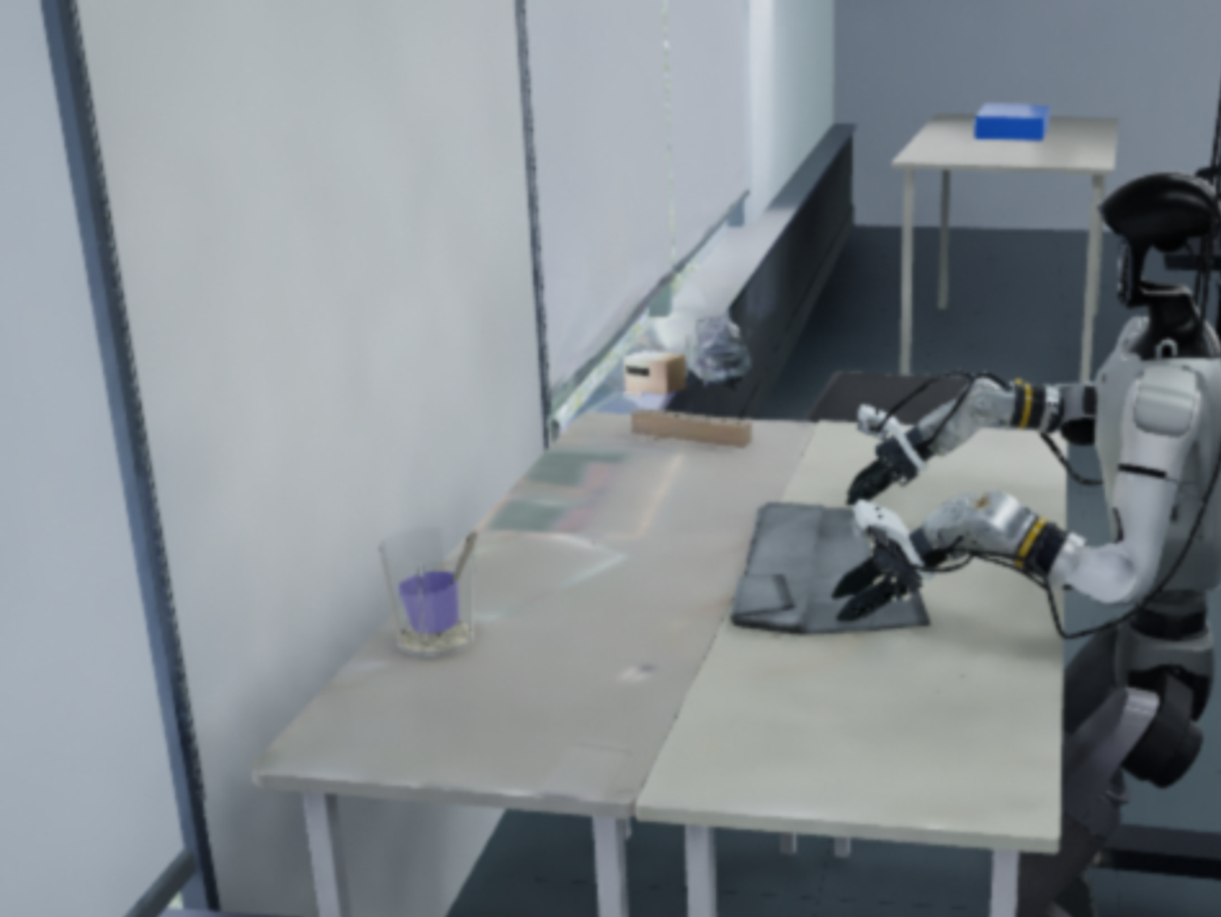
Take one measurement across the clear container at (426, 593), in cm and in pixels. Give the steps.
Real span ≈ 15.4 cm
Edge pixels: (426, 525), (426, 656)
Apparent span = 656 - 525 = 131 px
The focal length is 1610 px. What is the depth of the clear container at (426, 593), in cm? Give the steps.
Depth = focal length × real span / apparent span = 1610 × 15.4 / 131 = 189.3 cm
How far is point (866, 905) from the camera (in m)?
2.677
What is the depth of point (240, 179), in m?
1.839
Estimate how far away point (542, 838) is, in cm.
286.6
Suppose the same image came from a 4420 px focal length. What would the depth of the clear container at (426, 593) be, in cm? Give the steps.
Depth = focal length × real span / apparent span = 4420 × 15.4 / 131 = 519.6 cm
